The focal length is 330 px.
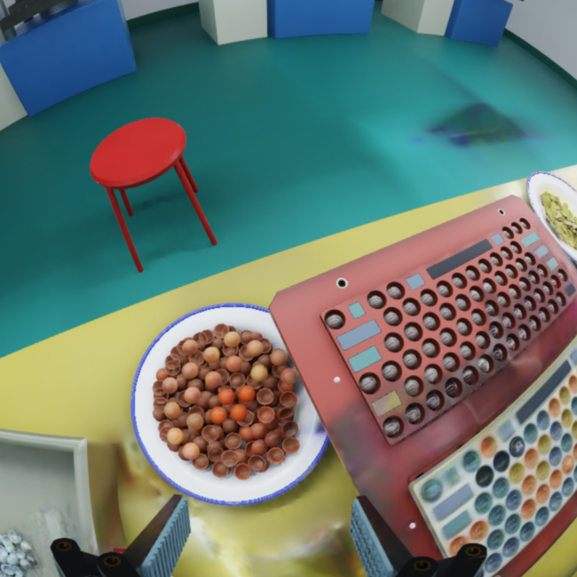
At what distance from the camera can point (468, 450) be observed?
0.195 meters

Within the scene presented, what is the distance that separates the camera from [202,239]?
1.280 m

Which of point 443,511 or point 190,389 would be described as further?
point 190,389

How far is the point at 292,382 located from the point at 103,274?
3.924ft

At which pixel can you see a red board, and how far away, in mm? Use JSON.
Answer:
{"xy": [479, 291], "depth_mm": 271}

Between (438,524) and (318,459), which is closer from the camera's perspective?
(438,524)

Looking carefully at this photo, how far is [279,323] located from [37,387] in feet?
0.999

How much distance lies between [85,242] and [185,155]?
66.0 centimetres

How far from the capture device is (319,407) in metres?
0.225

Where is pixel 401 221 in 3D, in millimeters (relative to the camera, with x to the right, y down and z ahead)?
(151, -89, 409)

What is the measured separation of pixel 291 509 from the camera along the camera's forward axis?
0.258m

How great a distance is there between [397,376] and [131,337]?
0.895 feet

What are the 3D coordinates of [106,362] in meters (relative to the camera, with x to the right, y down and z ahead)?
(-0.200, 0.081, 0.313)

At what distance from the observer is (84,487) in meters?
0.195

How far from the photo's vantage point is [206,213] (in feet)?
4.398

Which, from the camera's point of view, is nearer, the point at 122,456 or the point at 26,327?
the point at 122,456

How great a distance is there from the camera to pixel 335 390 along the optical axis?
0.231 m

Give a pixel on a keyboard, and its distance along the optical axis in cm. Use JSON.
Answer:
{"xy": [549, 461], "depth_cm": 18.4}

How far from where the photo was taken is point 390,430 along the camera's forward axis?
215 millimetres
